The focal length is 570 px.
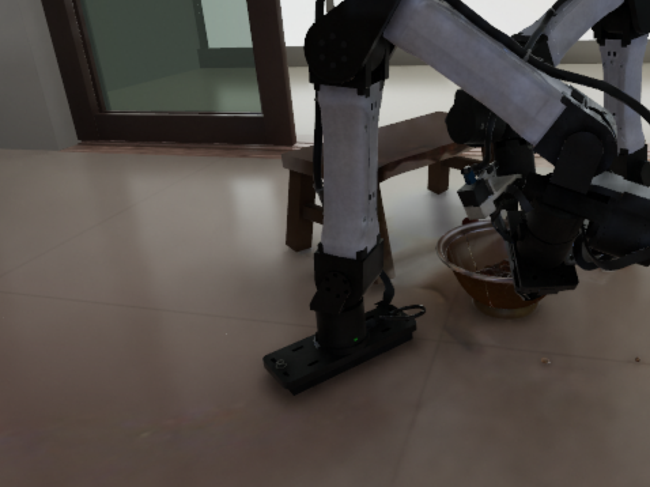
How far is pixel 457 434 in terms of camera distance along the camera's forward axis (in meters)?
0.608

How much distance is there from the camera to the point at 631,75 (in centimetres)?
86.6

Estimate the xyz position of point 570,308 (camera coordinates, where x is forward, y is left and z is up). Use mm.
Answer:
(799, -356, -94)

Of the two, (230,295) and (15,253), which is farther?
(15,253)

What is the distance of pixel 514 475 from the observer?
1.800 ft

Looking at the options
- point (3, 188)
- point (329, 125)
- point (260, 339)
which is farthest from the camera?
point (3, 188)

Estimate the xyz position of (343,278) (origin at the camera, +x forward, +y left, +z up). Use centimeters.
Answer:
(66.1, -2.3, -3.9)

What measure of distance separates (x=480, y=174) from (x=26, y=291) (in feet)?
2.547

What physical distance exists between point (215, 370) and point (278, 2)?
1.156 meters

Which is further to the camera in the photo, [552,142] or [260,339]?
[260,339]

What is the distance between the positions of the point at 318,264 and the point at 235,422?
0.199m

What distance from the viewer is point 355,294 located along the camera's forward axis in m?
0.669

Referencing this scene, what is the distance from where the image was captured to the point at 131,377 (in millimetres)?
776

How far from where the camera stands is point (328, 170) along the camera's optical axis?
630 millimetres

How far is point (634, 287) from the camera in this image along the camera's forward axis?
0.828 meters

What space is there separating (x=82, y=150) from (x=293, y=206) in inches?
46.39

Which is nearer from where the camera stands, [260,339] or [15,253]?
[260,339]

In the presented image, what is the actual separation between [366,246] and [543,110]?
0.253 metres

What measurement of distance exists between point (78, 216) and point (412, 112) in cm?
122.4

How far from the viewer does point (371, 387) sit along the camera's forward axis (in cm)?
69.7

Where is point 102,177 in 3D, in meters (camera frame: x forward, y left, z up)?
(1.633, 0.591, 0.181)

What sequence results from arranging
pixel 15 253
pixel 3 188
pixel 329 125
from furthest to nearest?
1. pixel 3 188
2. pixel 15 253
3. pixel 329 125

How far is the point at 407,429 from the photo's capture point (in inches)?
24.62
